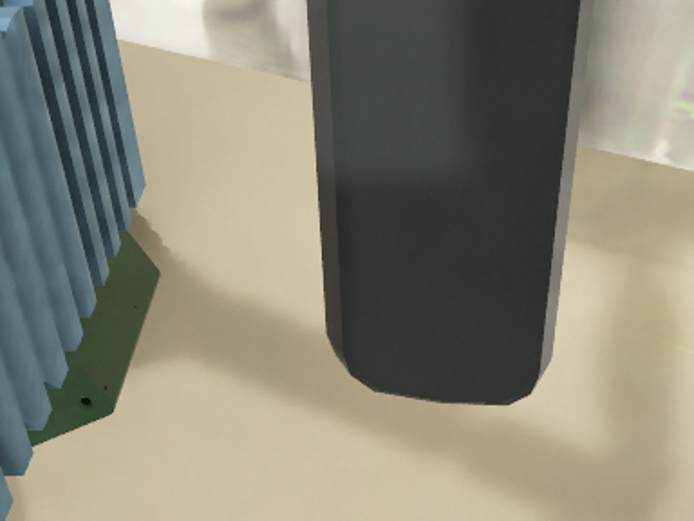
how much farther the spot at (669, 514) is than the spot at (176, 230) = 21.9 centimeters
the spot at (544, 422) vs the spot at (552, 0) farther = the spot at (544, 422)
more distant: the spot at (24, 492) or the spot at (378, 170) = the spot at (24, 492)
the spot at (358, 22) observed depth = 11.2 centimeters
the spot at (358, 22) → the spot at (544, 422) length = 105.2 centimeters
